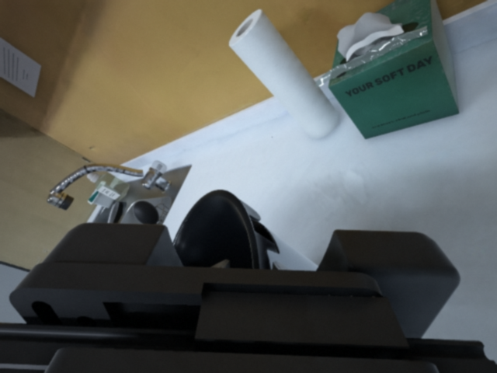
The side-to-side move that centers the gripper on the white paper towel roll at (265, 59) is 1.3 centimetres right.
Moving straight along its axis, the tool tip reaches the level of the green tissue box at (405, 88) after 22.7 centimetres.
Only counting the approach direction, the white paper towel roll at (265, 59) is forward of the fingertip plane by 30.6 centimetres.
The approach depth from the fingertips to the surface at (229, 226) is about 8.8 centimetres.
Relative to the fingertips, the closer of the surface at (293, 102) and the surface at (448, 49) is the surface at (293, 102).
